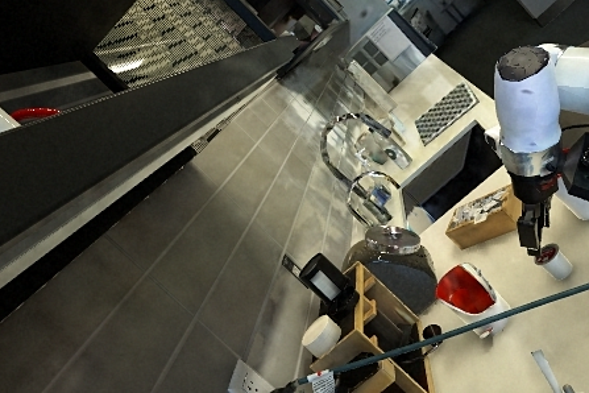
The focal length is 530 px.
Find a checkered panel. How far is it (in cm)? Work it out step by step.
Position in the image: (434, 120)
Endpoints: (419, 133), (471, 91)
Apparent size = √((471 − 419)² + (133 − 91)²) = 67 px
Actual size ≈ 28.2 cm
Depth = focal length × actual size / apparent size = 530 × 28.2 / 67 = 223.1 cm
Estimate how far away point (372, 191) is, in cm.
199.0
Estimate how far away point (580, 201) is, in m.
0.96
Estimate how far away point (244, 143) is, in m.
1.52
